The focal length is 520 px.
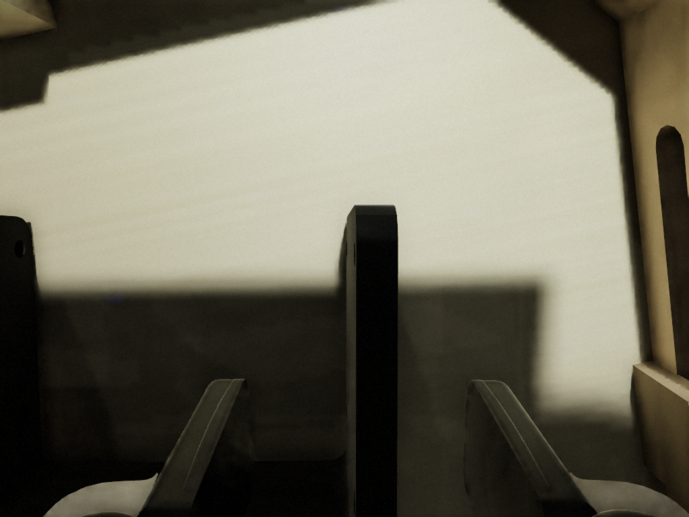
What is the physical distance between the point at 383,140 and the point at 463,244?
3.3 centimetres

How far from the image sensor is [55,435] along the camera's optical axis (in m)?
0.136

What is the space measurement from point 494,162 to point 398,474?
86 mm

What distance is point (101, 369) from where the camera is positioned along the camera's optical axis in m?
0.133

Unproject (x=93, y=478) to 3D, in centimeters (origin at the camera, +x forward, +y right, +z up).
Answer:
(12.4, -6.0, -5.3)

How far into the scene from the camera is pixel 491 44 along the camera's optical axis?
121mm

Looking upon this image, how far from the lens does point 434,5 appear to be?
120 millimetres

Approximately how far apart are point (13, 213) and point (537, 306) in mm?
133

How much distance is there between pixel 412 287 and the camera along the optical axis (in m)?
0.131

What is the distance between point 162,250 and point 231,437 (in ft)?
0.210

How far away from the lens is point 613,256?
0.430 feet

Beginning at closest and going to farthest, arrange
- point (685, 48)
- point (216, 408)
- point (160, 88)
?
1. point (216, 408)
2. point (685, 48)
3. point (160, 88)

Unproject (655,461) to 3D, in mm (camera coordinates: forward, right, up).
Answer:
(135, 81, -53)

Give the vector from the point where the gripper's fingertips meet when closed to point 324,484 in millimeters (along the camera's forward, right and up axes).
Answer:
(25, -7, -22)

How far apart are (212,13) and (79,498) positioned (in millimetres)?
102

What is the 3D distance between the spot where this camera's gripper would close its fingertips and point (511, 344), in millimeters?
57

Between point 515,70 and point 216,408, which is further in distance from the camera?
point 515,70

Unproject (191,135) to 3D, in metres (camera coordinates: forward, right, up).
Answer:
(0.124, -0.037, 0.029)

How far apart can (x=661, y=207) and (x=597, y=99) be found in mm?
29

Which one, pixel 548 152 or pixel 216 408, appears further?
pixel 548 152

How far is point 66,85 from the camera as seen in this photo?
121mm

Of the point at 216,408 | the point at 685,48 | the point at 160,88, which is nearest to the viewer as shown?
the point at 216,408

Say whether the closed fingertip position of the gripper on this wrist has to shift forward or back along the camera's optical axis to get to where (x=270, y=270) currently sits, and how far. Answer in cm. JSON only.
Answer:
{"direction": "forward", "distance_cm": 3.4}

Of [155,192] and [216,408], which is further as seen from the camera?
[155,192]

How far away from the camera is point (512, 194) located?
128mm

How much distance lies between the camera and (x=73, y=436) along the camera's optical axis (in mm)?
137

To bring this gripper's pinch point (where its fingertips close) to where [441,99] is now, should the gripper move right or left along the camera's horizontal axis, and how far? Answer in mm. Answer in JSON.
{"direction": "right", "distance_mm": 21}
